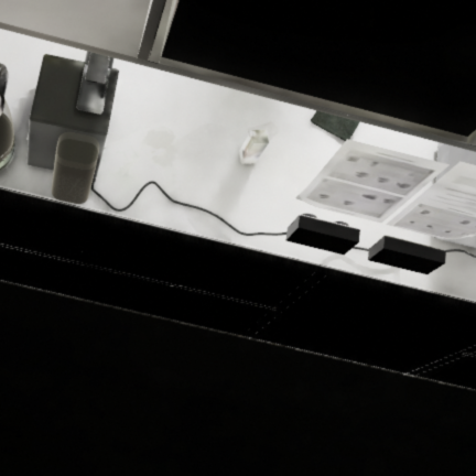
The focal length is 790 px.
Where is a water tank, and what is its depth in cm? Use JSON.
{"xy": [73, 158], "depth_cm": 175.3}
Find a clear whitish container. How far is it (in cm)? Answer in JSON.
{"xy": [258, 142], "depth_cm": 196.6}
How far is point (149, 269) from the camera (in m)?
2.277
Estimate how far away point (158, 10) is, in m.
1.212
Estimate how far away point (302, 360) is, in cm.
286.5
